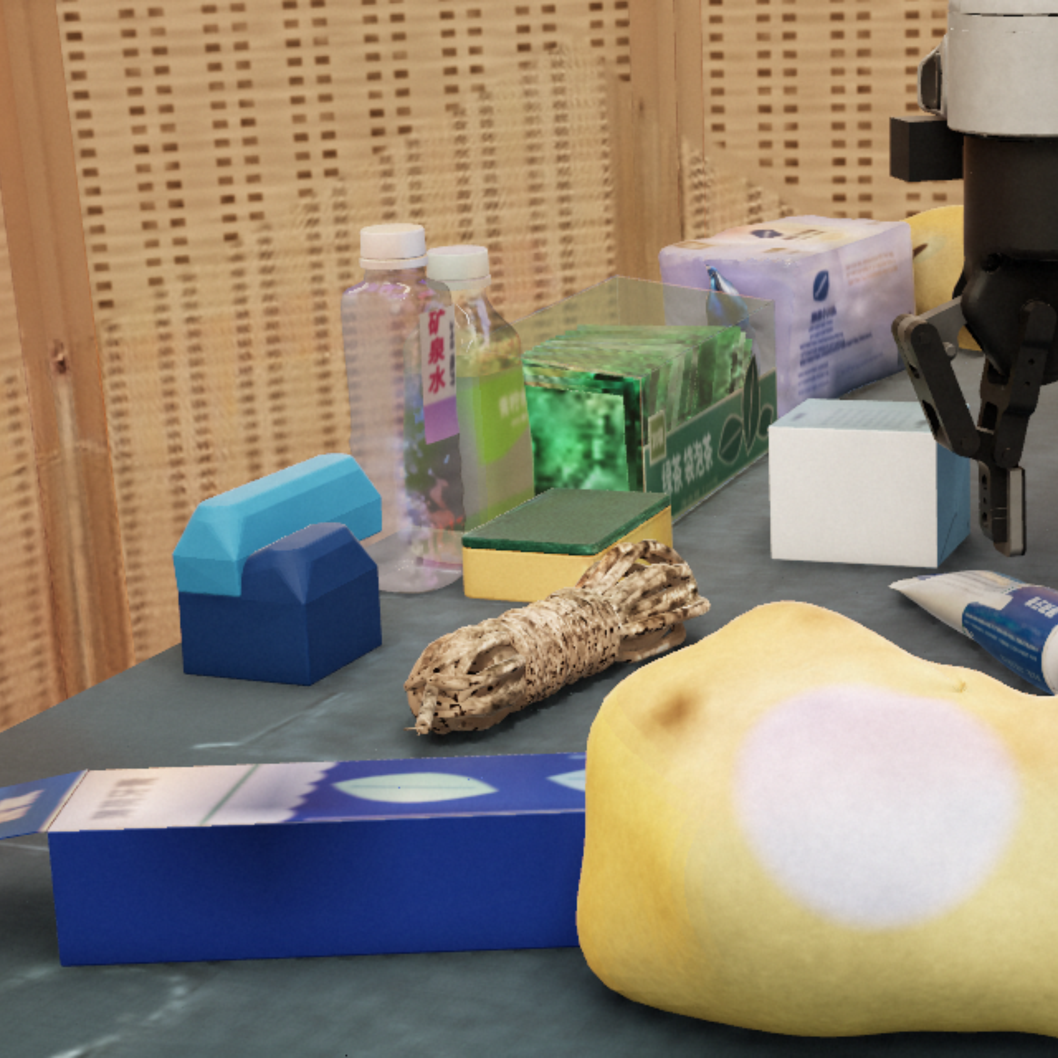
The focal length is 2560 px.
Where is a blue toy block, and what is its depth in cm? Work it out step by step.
Pixel: (270, 581)
Edge pixels: (175, 569), (378, 569)
Size in the image = 378 - 175 = 203 px
Actual size ≈ 9.1 cm
Depth = focal length · actual size / size in the image = 2560 · 9.1 / 203 = 114.8 cm
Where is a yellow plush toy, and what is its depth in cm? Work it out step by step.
Pixel: (919, 867)
Edge pixels: (893, 1031), (966, 667)
Size in the image = √((966 - 893)² + (1031 - 667)²) = 371 px
Actual size ≈ 10.6 cm
Depth = focal length · actual size / size in the image = 2560 · 10.6 / 371 = 73.1 cm
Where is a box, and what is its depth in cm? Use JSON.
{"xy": [830, 483], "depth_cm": 125.4}
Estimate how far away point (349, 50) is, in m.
1.997
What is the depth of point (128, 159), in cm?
195.1
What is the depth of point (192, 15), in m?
1.946
